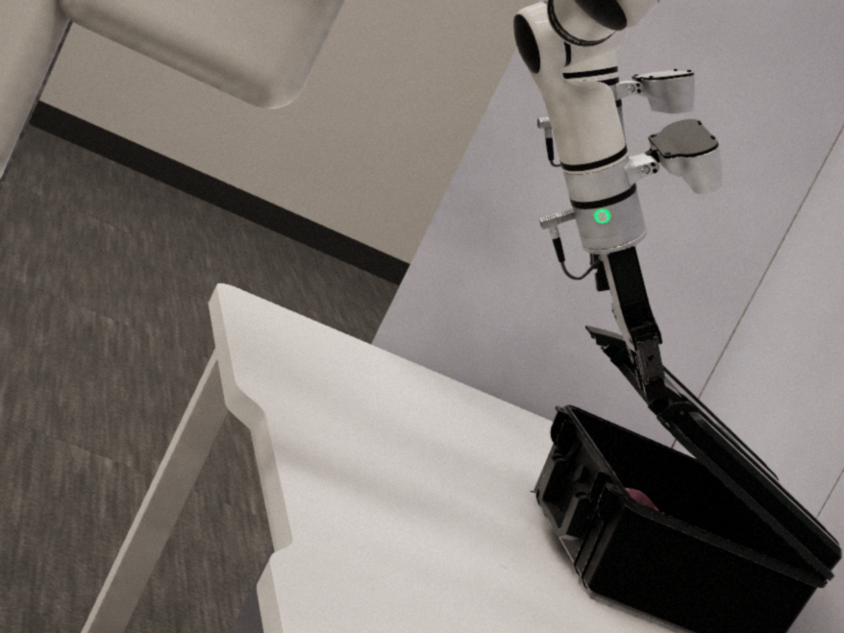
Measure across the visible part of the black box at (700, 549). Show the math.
Actual size ≈ 32.3 cm
Opposite edges: (556, 411), (787, 632)
Size in pixels = √((787 - 556)² + (632 - 411)²) = 320 px
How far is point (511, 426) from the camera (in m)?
2.128
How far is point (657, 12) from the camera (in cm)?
213.9
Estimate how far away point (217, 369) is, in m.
2.089
